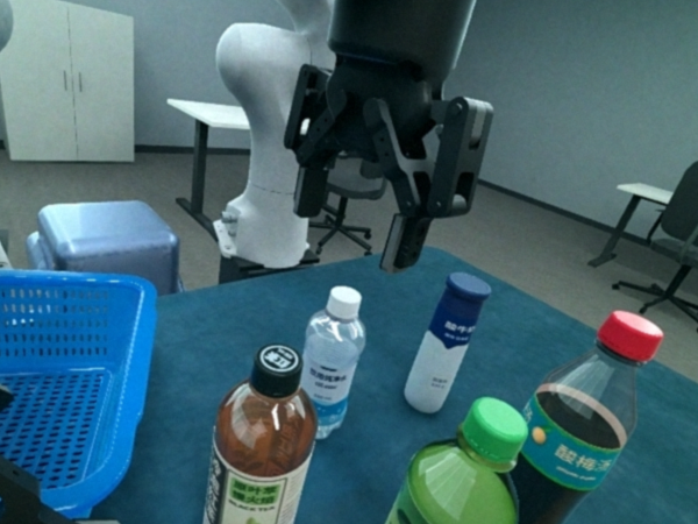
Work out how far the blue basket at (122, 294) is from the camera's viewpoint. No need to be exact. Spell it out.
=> Seventeen inches
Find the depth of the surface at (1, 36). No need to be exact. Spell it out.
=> Sixteen inches
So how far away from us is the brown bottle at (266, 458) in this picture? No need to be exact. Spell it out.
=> Nine inches
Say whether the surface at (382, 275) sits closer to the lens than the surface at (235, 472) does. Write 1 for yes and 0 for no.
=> 0
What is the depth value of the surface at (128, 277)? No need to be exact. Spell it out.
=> Seventeen inches
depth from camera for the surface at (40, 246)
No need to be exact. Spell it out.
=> Twenty-eight inches
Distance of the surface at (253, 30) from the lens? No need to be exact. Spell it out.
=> Twenty-two inches
